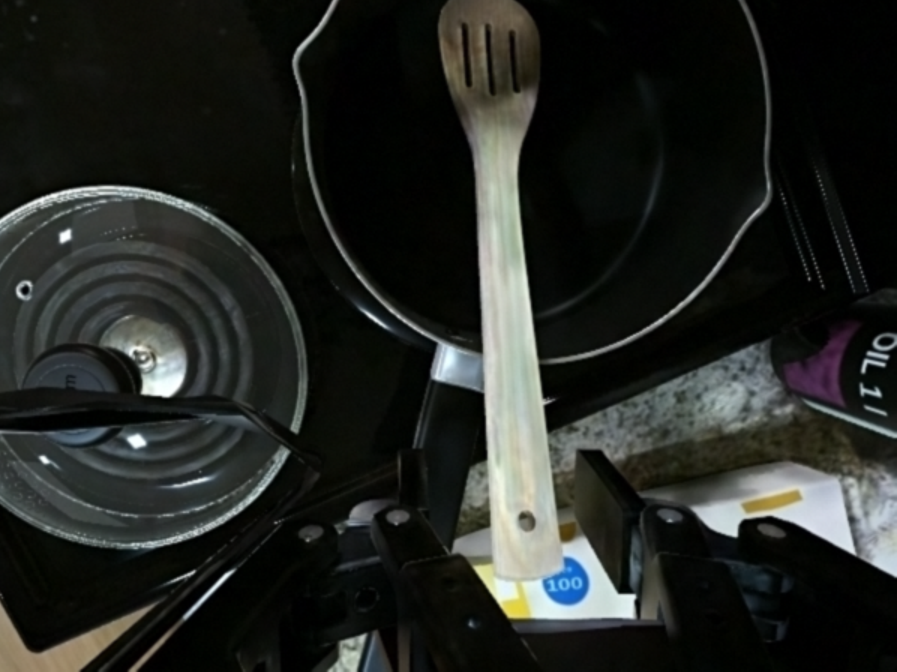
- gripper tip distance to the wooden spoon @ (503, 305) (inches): 4
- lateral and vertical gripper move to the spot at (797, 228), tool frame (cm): 23 right, 7 up
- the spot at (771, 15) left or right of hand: right
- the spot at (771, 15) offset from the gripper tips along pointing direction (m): 0.19
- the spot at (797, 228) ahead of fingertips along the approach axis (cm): 20
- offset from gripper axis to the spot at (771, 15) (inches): 8 right, 8 up
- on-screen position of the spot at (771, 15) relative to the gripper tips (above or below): above
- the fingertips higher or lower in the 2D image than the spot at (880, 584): higher
